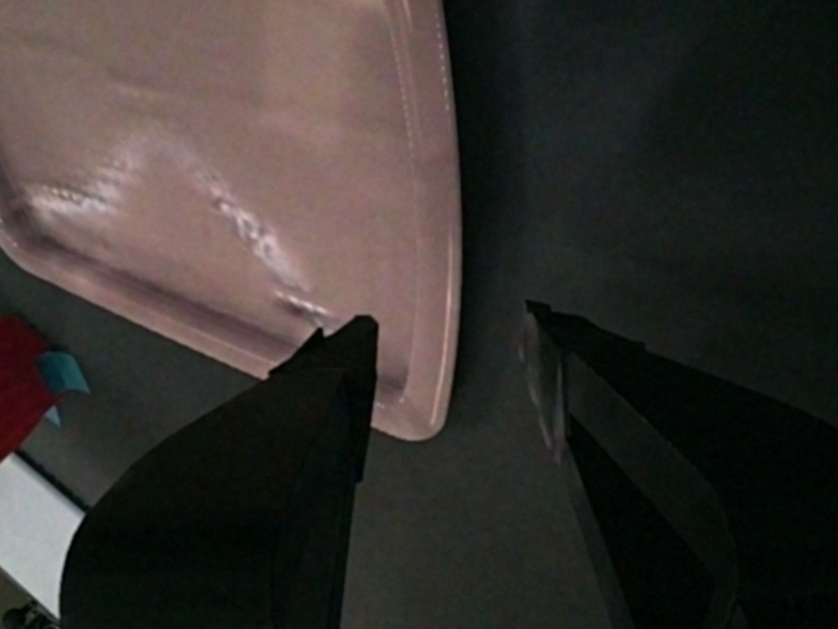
**Question:** How far across, left or right, is the spot at pixel (38, 269) from the jaws, in centimeters? Roughly is fine. Positive means right.
**Answer:** -15

**Question:** Quick check: fingertips to the spot at pixel (482, 560), along the approach axis, how far, in centimeters? Roughly is fine.
**Answer:** 4

**Question:** Distance from the jaw tips to the spot at pixel (105, 108) along the approach axis, in centimeters? Roughly is fine.
**Answer:** 11

**Question:** how far forward must the claw go to be level with the spot at pixel (38, 269)
Use centimeters. Roughly is fine.
**Answer:** 14

**Question:** Must the end effector translate rightward to align with the spot at pixel (482, 560)?
**Answer:** Yes

**Question:** Could you work out how far sideways the hand must move to line up with the spot at pixel (105, 108), in centimeters? Roughly is fine. Count right as positive.
**Answer:** -10

